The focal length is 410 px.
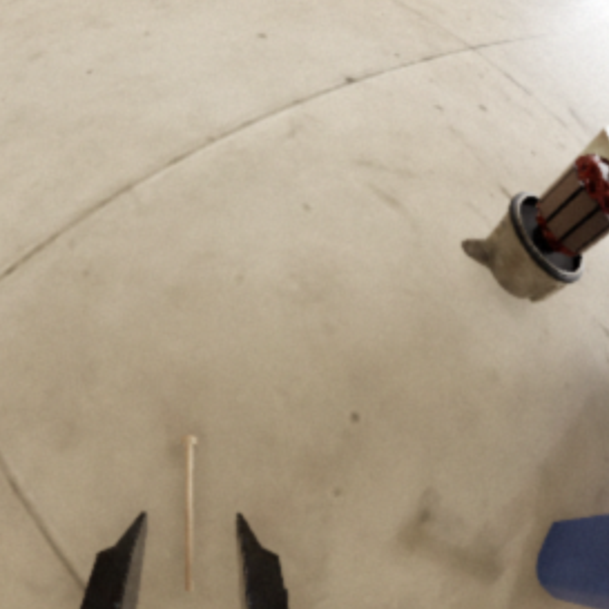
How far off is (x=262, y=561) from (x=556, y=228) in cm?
21.1

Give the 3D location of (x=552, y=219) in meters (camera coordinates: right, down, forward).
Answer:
(0.135, -0.051, 0.197)

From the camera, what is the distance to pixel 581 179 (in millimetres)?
174

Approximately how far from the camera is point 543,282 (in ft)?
0.71

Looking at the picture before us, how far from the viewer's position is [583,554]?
0.16m

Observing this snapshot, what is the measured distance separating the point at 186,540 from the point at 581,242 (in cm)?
24.5

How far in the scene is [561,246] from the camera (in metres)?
0.20

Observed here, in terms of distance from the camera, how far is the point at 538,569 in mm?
177

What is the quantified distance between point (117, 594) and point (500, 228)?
0.838ft

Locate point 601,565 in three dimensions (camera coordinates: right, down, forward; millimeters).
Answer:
(160, 113, 143)

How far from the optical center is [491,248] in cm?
24.2

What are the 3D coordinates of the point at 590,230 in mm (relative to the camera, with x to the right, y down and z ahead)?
(150, -45, 181)

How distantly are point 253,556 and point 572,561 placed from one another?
17.8 cm

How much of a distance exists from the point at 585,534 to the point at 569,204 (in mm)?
168

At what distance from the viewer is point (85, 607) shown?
3.07 inches

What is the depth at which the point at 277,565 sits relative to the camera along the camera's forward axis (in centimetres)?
10.9

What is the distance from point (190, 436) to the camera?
16.6cm
